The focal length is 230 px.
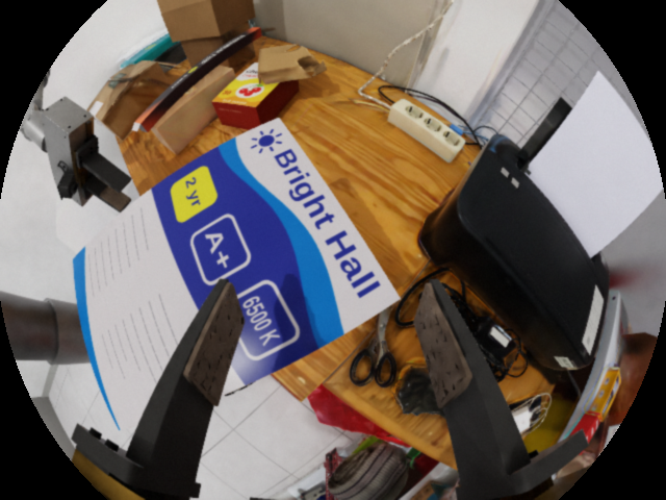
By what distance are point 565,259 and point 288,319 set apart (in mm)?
377

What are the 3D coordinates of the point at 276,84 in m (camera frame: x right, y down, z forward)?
(-0.107, -0.310, 0.351)

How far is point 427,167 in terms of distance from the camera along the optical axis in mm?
386

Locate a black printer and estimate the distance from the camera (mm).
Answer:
[508, 224], 226 mm

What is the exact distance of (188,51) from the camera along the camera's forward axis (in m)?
0.39

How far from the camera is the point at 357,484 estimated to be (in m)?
0.45

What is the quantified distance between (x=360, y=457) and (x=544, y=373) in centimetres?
59.7

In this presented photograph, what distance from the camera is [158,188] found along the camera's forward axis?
157mm

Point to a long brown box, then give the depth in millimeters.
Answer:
(184, 115), 334 millimeters

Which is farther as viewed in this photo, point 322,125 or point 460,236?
point 322,125

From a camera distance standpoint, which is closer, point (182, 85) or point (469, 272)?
point (469, 272)

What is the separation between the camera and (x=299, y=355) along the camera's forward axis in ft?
0.42

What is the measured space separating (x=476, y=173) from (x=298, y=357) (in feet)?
0.93

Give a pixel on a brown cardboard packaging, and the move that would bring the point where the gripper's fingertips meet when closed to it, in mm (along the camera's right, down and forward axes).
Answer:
(269, 65), offset (-119, -374, 235)

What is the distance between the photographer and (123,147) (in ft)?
1.30

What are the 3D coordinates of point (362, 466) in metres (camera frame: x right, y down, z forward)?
(0.093, 0.681, 0.502)

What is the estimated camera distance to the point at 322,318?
5.28 inches

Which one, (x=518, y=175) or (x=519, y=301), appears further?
(x=518, y=175)

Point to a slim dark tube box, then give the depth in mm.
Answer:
(236, 45), 353 mm

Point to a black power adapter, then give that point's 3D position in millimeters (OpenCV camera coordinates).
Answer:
[486, 326], at (216, 108, 265)

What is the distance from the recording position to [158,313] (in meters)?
0.13

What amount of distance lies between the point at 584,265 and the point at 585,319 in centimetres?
8.8
